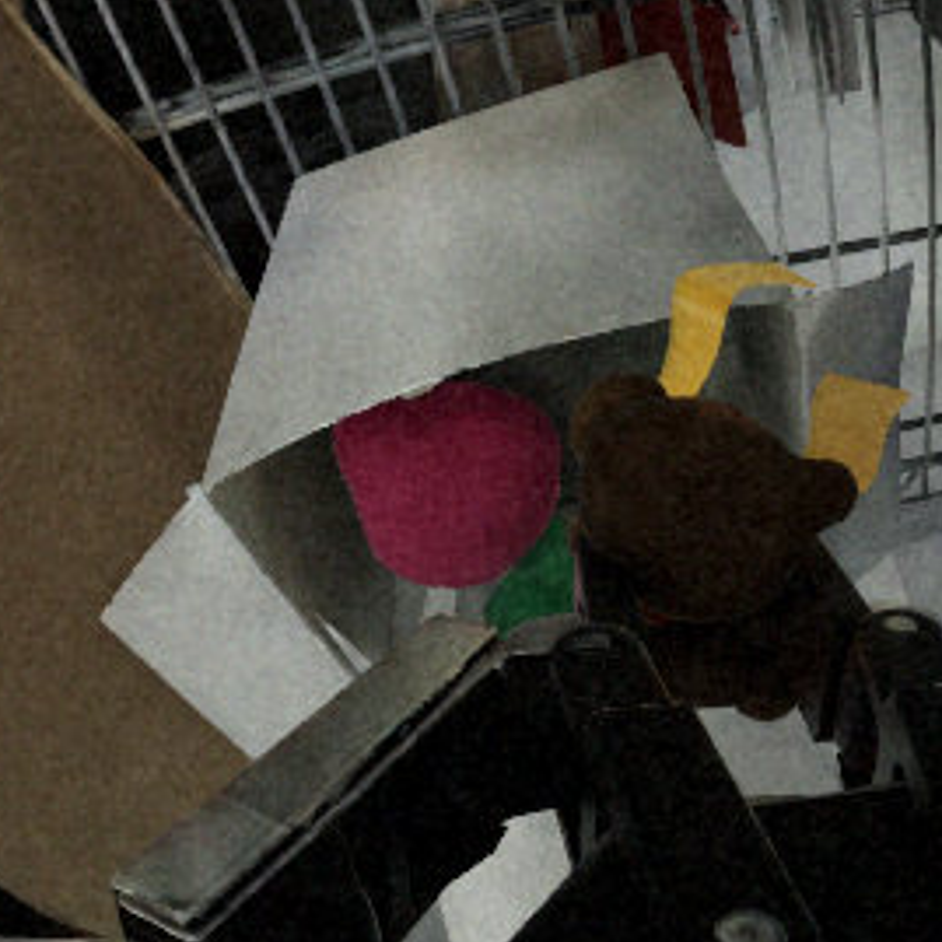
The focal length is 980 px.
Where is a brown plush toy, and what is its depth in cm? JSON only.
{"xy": [751, 502], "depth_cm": 13.7}
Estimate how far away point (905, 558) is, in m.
1.081
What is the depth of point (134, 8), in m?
0.625
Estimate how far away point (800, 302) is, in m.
0.198
